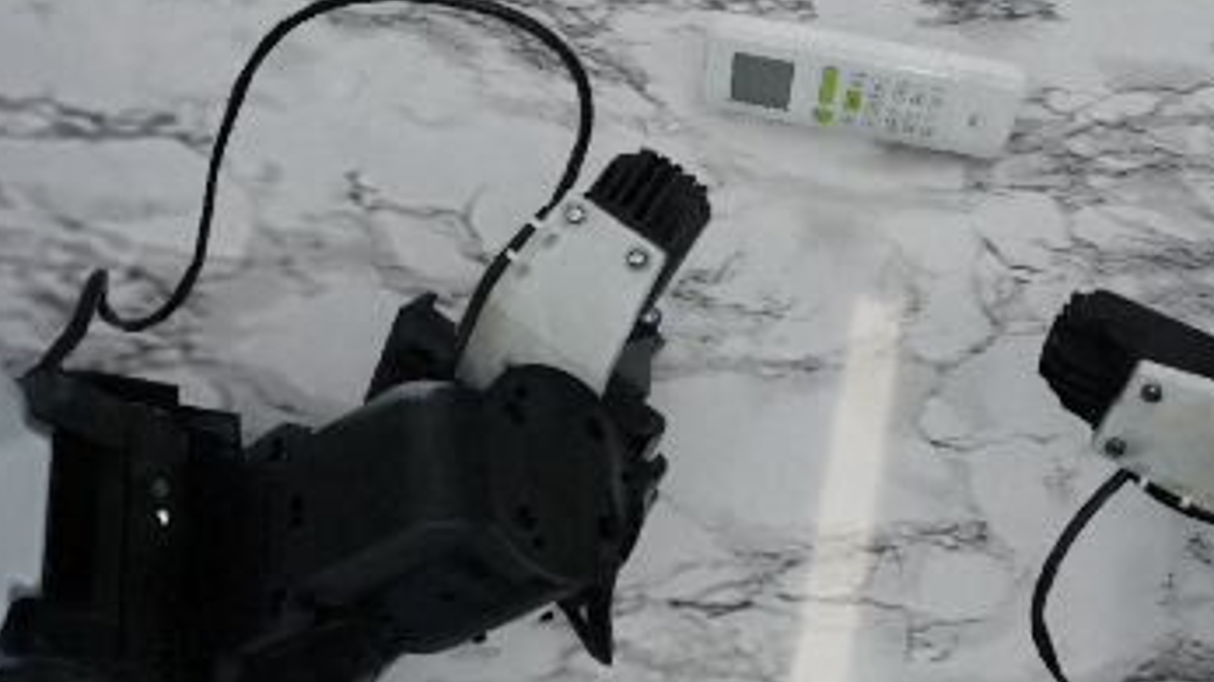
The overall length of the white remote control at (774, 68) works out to 13.8 centimetres.
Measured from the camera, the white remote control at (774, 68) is 61.3 centimetres away.
